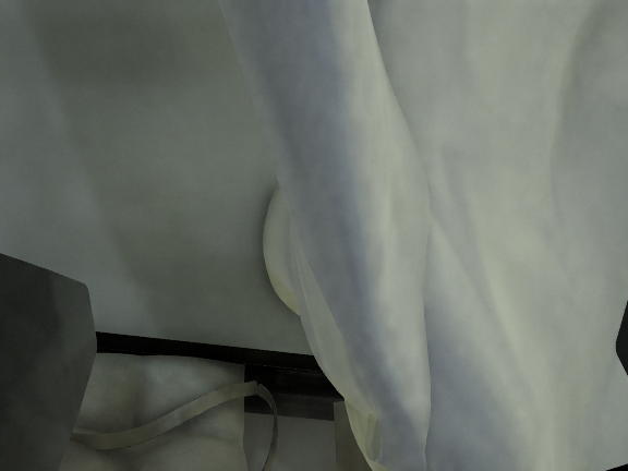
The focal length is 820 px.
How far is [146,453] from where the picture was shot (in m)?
0.502

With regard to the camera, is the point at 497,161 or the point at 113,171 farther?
the point at 113,171

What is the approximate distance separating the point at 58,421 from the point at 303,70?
0.404 feet

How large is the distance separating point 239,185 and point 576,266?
23.6 cm

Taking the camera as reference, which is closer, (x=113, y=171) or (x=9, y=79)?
(x=9, y=79)

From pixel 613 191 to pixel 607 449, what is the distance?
12.3cm

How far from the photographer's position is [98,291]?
54.4 centimetres

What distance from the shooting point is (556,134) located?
0.311 m

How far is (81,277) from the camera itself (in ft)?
1.759

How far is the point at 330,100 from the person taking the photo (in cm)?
20.3

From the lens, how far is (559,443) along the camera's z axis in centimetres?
35.3

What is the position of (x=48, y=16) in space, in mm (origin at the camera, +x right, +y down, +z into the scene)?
(-143, -118, 437)

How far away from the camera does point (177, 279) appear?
1.788 feet

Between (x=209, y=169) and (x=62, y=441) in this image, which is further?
(x=209, y=169)

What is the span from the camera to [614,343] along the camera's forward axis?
1.170 feet

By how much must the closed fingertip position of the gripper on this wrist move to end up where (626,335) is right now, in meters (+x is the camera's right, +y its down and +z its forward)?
(0.037, 0.003, 0.000)

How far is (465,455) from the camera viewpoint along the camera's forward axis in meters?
0.304

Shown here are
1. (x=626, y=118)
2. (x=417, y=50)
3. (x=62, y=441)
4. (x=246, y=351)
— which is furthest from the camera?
(x=246, y=351)

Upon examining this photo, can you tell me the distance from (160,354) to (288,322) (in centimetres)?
10.1

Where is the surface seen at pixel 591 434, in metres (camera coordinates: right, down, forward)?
(0.123, 0.089, 0.369)

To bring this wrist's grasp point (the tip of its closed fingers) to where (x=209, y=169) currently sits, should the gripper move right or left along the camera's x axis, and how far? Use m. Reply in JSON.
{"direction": "left", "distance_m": 0.070}

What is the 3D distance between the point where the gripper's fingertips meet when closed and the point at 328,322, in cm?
25.6

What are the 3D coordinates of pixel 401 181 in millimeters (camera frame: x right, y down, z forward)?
(26, -16, 245)

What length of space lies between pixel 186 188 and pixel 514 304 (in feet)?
0.834

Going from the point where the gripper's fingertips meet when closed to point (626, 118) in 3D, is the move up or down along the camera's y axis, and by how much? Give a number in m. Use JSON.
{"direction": "up", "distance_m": 0.055}

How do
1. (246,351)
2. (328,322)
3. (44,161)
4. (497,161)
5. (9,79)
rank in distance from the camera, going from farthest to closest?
(246,351) > (44,161) > (9,79) > (328,322) > (497,161)

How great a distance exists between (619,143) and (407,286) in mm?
118
